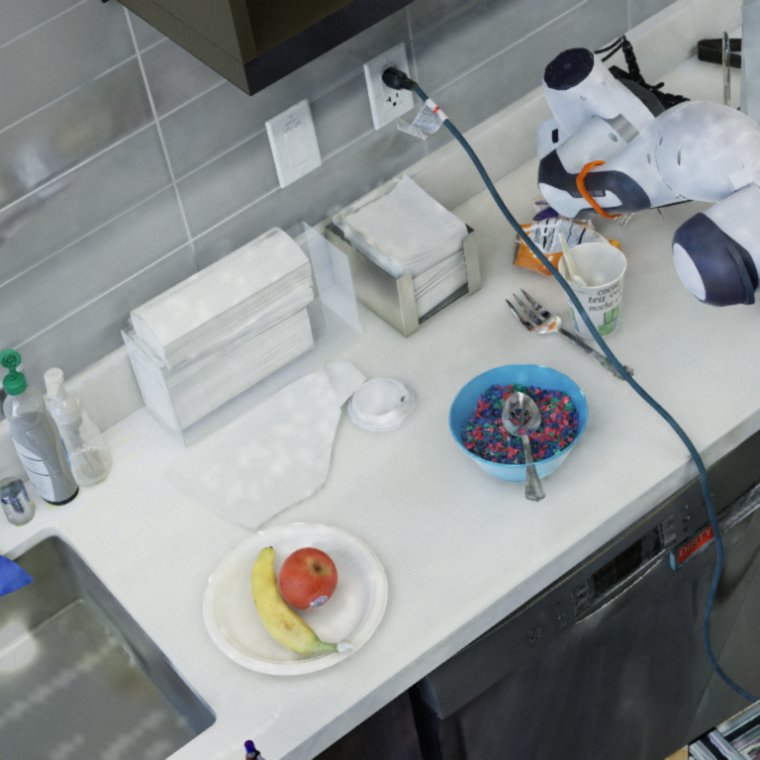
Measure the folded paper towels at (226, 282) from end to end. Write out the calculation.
Physical span: about 23.5 cm
Opposite edges: (148, 328), (295, 242)
Apparent span = sqrt((295 - 148)^2 + (328 - 242)^2) = 170 px
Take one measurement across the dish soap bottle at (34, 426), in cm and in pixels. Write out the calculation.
Physical span: about 6.0 cm
Opposite edges: (11, 437), (54, 418)
Apparent span = sqrt((54 - 11)^2 + (437 - 418)^2) = 47 px
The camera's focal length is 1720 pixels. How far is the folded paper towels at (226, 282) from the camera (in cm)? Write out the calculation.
Depth = focal length * physical span / apparent span = 1720 * 23.5 / 170 = 237.8 cm
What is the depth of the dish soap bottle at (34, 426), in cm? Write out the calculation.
Depth = focal length * physical span / apparent span = 1720 * 6.0 / 47 = 219.6 cm
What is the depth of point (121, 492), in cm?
229.7
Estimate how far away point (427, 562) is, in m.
2.123
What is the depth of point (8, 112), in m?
2.029
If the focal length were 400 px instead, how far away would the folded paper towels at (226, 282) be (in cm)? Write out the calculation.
Depth = focal length * physical span / apparent span = 400 * 23.5 / 170 = 55.3 cm
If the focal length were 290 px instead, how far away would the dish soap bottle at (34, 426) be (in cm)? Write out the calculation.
Depth = focal length * physical span / apparent span = 290 * 6.0 / 47 = 37.0 cm
